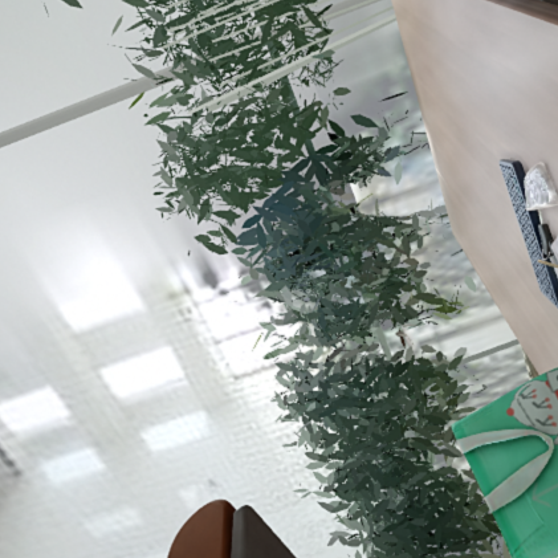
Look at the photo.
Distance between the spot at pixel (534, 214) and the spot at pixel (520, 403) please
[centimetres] 32.7cm
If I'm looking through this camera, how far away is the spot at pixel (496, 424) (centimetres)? 104.2cm
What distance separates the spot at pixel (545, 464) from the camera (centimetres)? 93.6cm
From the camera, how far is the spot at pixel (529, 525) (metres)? 0.928m
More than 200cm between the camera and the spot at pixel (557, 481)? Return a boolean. false
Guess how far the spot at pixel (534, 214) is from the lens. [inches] 38.8in
